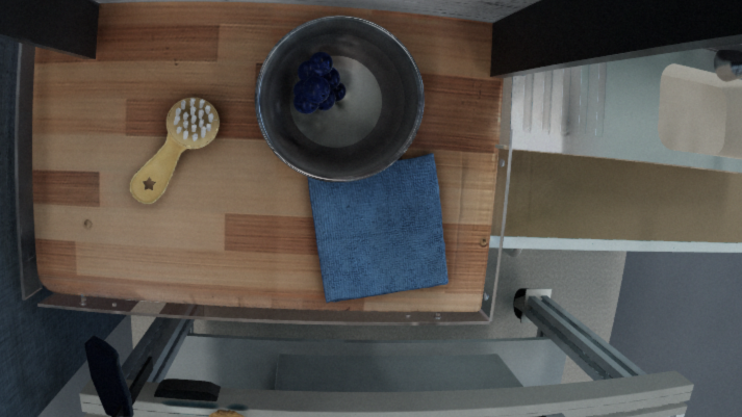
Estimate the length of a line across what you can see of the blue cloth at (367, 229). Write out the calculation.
Real size ≈ 10.2 cm
Opposite edges: (315, 238), (442, 218)
Size in the image = √((442 − 315)² + (238 − 218)²) = 129 px
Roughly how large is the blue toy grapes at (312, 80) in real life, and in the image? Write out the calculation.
Real size ≈ 4.1 cm
Opposite edges: (303, 61), (326, 111)
Size in the image = √((326 − 303)² + (111 − 61)²) = 55 px
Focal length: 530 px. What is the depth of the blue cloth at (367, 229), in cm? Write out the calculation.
Depth = focal length × real size ÷ size in the image = 530 × 10.2 ÷ 129 = 41.9 cm
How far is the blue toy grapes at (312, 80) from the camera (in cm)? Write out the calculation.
Depth = focal length × real size ÷ size in the image = 530 × 4.1 ÷ 55 = 39.5 cm
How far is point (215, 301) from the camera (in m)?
0.424
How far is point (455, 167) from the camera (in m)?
0.414
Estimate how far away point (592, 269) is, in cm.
98.0
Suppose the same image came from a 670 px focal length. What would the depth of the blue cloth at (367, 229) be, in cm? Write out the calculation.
Depth = focal length × real size ÷ size in the image = 670 × 10.2 ÷ 129 = 53.0 cm
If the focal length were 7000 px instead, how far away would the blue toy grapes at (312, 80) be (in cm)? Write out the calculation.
Depth = focal length × real size ÷ size in the image = 7000 × 4.1 ÷ 55 = 521.8 cm
